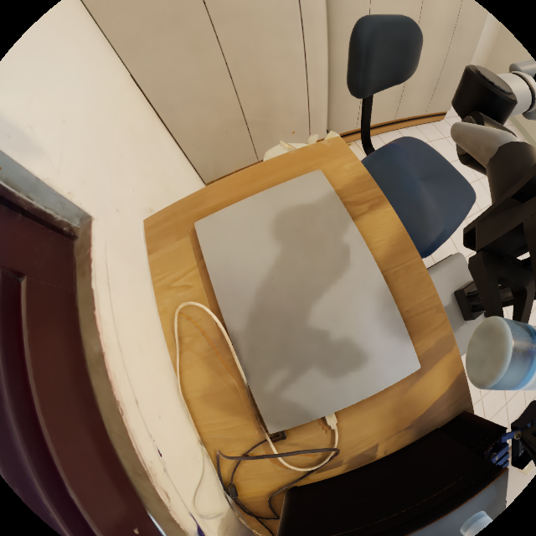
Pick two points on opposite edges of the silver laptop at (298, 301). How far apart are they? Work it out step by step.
Actual size: about 24.2 cm
Edge pixels: (227, 331), (379, 268)
Size in the image = sqrt((379 - 227)^2 + (331 - 268)^2) = 165 px
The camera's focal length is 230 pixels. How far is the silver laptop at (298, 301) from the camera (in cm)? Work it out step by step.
Depth = focal length * actual size / size in the image = 230 * 24.2 / 165 = 33.7 cm
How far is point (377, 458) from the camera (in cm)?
25.5
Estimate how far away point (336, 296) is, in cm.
31.9
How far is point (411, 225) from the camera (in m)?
0.641
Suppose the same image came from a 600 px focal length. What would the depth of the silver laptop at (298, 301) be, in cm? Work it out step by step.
Depth = focal length * actual size / size in the image = 600 * 24.2 / 165 = 88.0 cm
